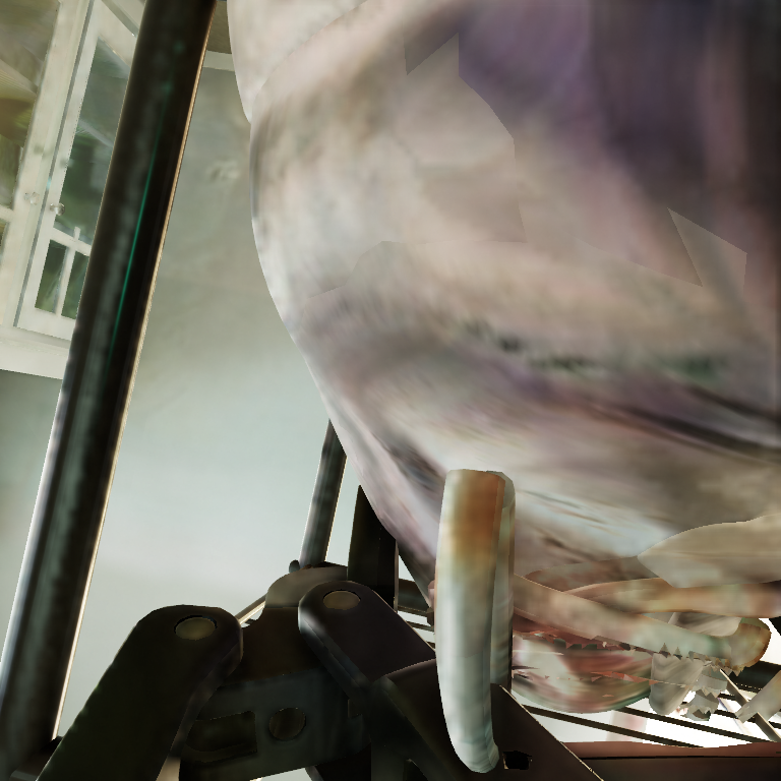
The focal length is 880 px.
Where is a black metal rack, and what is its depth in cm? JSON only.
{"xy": [55, 519], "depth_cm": 17.7}
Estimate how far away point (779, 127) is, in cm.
3.6
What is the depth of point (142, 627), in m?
0.11
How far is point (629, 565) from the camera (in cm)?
10.3
